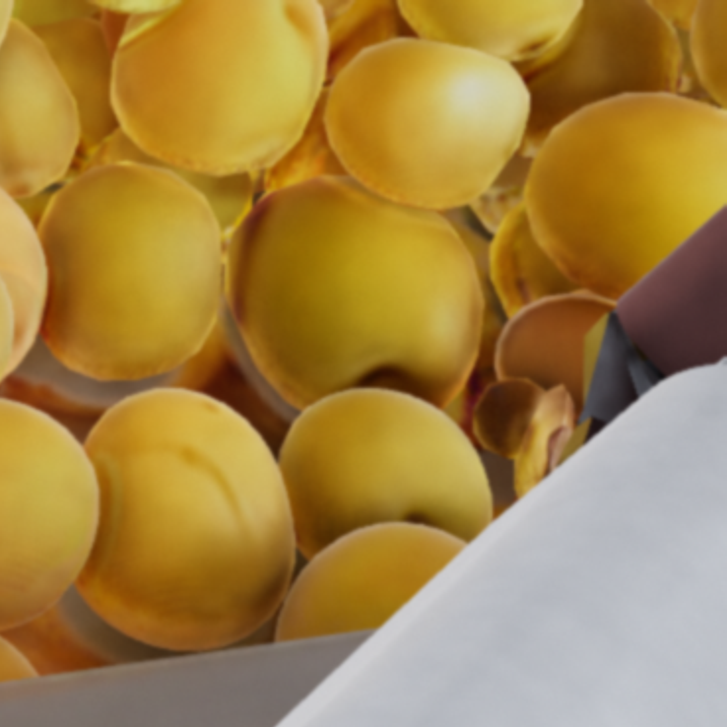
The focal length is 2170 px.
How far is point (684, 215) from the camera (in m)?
0.359
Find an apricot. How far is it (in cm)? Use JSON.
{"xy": [209, 507], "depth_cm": 33.3}
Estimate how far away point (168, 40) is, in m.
0.364
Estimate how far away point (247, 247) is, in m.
0.386
